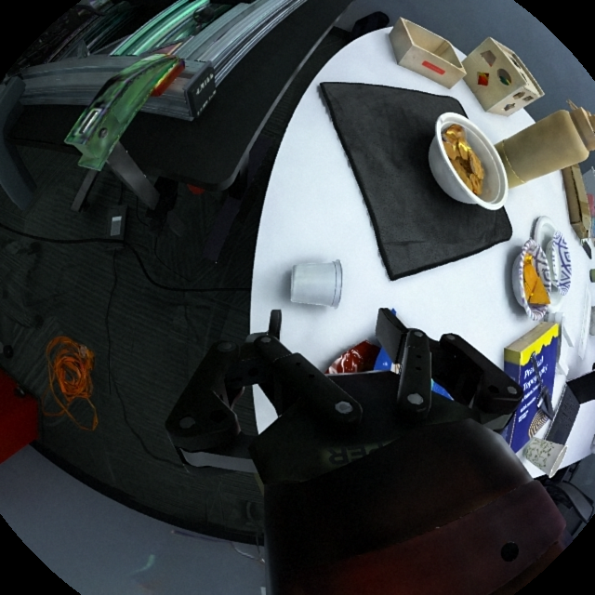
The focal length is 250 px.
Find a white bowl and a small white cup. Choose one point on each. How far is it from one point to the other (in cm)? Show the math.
White bowl: pixel (495, 165), depth ≈ 27.6 cm
Small white cup: pixel (310, 282), depth ≈ 23.2 cm
Difference across the image ≈ 35.8 cm
Depth difference = 27.6 - 23.2 = 4.4 cm
Total distance = √(difference across the image² + depth difference²) = √(35.8² + 4.4²) = 36.1 cm
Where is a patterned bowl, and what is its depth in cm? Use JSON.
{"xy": [561, 270], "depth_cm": 38.8}
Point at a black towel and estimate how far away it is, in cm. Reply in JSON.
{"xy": [379, 113], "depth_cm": 29.2}
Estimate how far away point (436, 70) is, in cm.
29.4
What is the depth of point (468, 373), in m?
0.10
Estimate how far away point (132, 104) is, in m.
0.10
